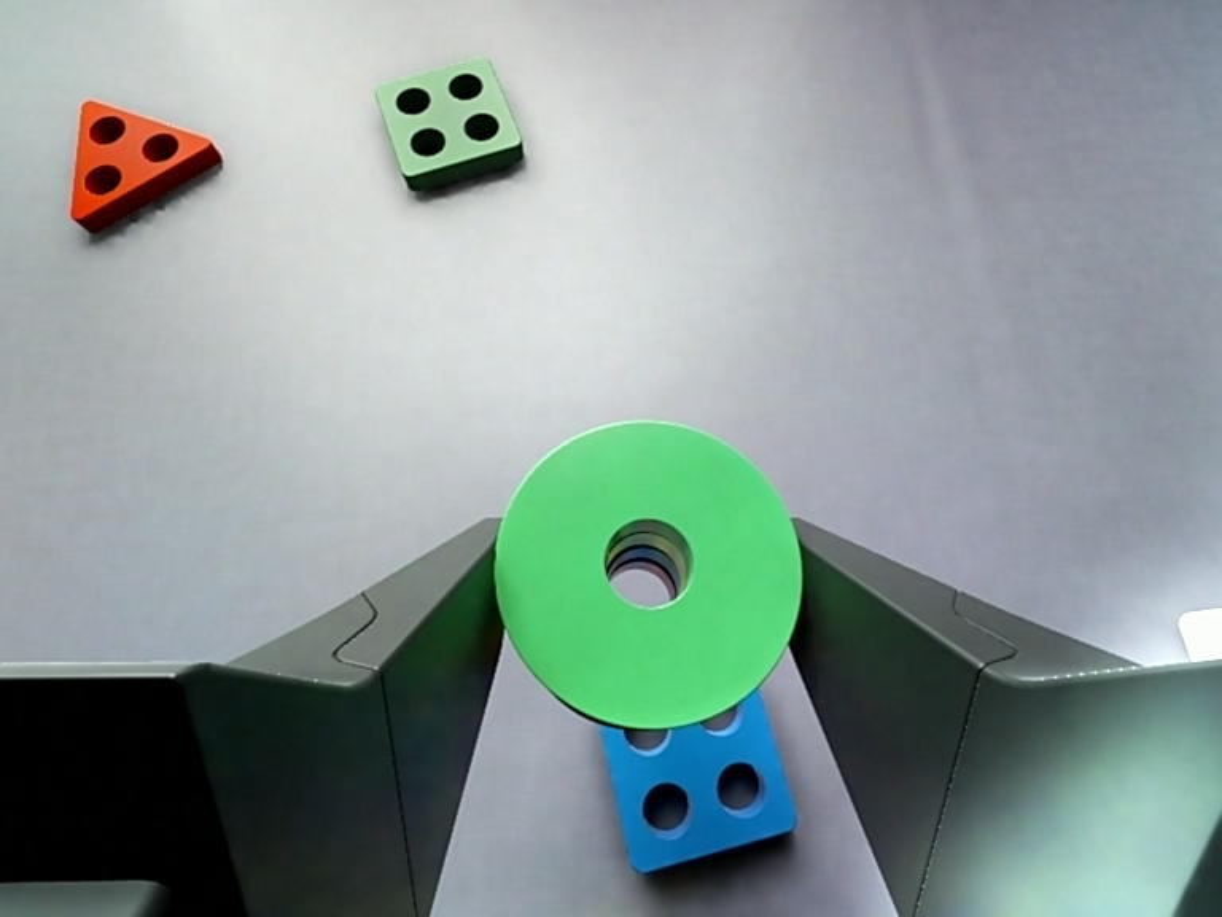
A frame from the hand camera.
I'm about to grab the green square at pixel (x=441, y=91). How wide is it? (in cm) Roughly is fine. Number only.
4
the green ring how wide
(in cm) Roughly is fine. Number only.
4
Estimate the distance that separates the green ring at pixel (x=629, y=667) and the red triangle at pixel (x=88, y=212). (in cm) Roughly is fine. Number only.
25
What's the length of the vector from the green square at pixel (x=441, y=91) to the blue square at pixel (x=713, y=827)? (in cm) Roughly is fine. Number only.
26
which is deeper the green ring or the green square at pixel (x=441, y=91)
green square
